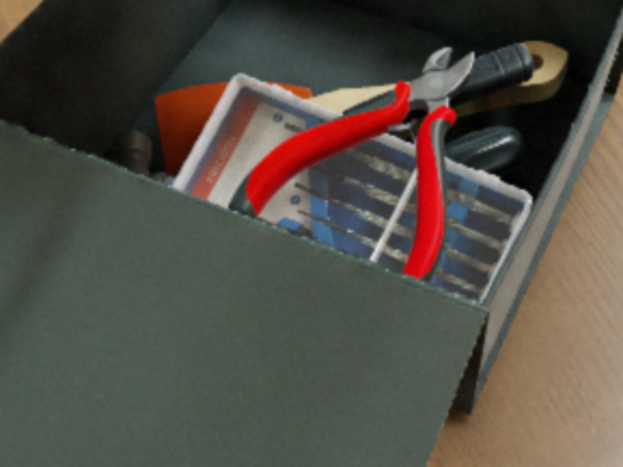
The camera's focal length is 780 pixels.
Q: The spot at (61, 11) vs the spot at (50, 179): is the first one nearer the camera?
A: No
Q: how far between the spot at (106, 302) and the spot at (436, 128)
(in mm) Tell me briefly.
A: Roughly 132 mm.
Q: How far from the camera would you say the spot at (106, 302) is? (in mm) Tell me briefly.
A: Around 250 mm.
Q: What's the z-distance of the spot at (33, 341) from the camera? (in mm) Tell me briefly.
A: Somewhere near 256 mm.
